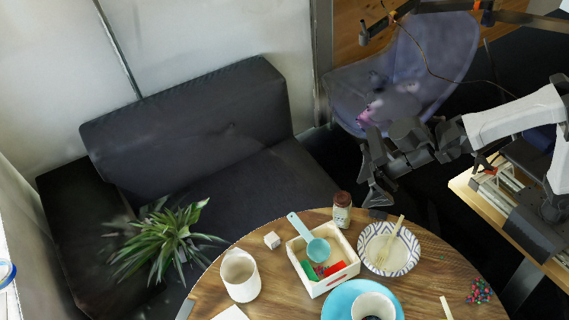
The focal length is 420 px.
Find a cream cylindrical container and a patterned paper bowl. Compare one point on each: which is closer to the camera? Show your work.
Cream cylindrical container: pixel (249, 283), depth ≈ 92.6 cm
Patterned paper bowl: pixel (378, 234), depth ≈ 108.6 cm
Comparison: 92.6 < 108.6
Closer to the camera: cream cylindrical container
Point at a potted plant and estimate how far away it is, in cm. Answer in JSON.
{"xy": [177, 236], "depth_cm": 167.0}
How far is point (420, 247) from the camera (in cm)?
107.5
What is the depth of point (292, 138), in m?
2.262
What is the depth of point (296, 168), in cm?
211.8
